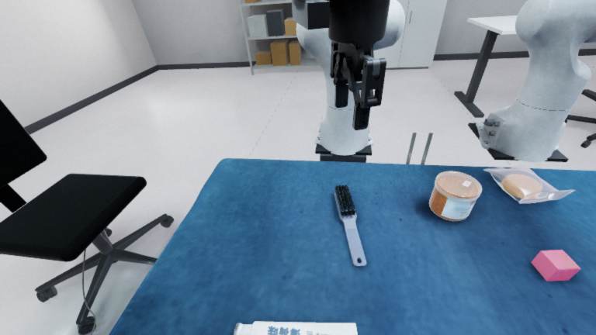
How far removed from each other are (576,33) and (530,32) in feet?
0.25

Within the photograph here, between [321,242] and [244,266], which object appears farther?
[321,242]

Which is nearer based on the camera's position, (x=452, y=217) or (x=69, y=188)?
(x=452, y=217)

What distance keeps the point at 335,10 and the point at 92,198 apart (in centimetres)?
125.4

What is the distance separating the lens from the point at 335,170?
704mm

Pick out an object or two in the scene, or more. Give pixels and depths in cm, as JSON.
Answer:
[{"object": "pink cube", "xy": [547, 266], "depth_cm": 41.6}, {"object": "bagged food", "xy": [531, 185], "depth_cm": 55.9}, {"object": "clear snack tub", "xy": [461, 210], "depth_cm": 50.7}]

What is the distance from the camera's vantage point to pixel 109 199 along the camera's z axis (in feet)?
3.48

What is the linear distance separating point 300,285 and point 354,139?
1.457ft

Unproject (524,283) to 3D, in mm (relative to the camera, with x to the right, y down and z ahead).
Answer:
(382, 195, 420)

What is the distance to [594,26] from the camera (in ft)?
1.62

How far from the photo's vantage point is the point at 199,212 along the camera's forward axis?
61.1cm

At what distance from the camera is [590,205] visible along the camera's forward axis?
0.54m

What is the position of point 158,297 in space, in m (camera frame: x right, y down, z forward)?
(-0.250, 0.233, 0.447)

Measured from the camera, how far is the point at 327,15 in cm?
27.5

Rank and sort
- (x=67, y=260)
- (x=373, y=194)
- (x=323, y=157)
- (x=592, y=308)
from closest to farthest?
(x=592, y=308), (x=373, y=194), (x=323, y=157), (x=67, y=260)

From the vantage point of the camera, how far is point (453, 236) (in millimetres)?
502

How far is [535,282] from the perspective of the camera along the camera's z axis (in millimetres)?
420

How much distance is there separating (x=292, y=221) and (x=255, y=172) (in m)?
0.22
